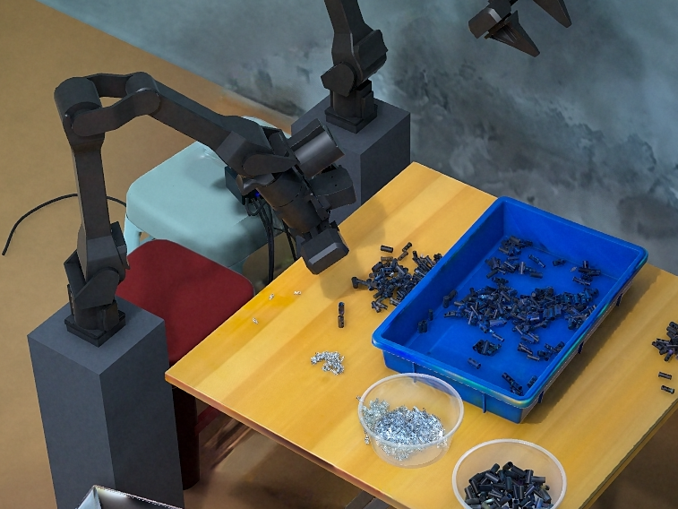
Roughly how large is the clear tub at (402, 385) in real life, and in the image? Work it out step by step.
True size ~ 13.5 cm
Edges: (370, 439), (460, 396)
Apparent size = sqrt((460 - 370)**2 + (439 - 396)**2) = 100 px
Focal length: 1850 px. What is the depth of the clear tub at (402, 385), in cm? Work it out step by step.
Distance = focal length * true size / apparent size = 1850 * 13.5 / 100 = 249.8 cm
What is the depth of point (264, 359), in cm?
259.8
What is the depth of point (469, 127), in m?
3.54
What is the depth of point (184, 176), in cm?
329.1
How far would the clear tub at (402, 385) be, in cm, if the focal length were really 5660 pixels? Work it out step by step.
Distance = focal length * true size / apparent size = 5660 * 13.5 / 100 = 764.1 cm
